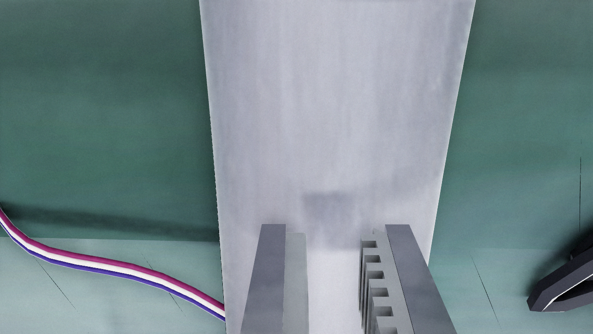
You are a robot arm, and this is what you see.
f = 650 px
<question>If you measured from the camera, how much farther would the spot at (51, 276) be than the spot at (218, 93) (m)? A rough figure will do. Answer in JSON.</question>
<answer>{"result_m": 0.07}</answer>
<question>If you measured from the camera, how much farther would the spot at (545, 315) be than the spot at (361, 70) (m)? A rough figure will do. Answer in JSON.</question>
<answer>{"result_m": 0.09}</answer>
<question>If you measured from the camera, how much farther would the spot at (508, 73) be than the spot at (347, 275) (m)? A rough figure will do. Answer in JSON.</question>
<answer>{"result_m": 0.03}</answer>
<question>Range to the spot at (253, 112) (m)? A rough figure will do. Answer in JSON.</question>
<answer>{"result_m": 0.10}</answer>
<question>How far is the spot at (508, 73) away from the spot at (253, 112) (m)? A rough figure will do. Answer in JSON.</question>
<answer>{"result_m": 0.07}</answer>
